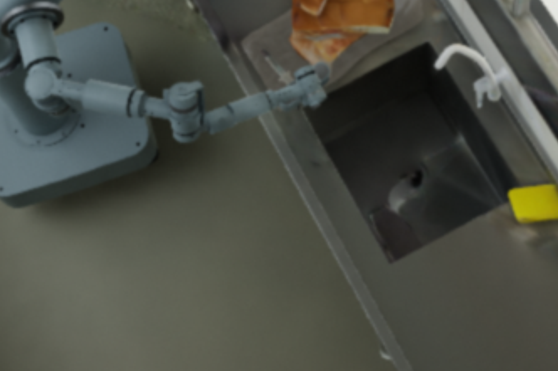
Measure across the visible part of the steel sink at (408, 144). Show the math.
Actual size ≈ 52.7 cm
Edges: (367, 72), (456, 229)
Apparent size = sqrt((456 - 367)^2 + (229 - 72)^2) = 180 px
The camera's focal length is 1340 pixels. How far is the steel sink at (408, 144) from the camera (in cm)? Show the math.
Distance from the camera = focal length * actual size / apparent size = 1340 * 52.7 / 180 = 392.3 cm
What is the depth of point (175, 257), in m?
4.524
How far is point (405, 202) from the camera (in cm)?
387.2
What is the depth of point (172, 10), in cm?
486.2
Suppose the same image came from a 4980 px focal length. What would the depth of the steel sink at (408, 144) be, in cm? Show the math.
Distance from the camera = focal length * actual size / apparent size = 4980 * 52.7 / 180 = 1458.0 cm
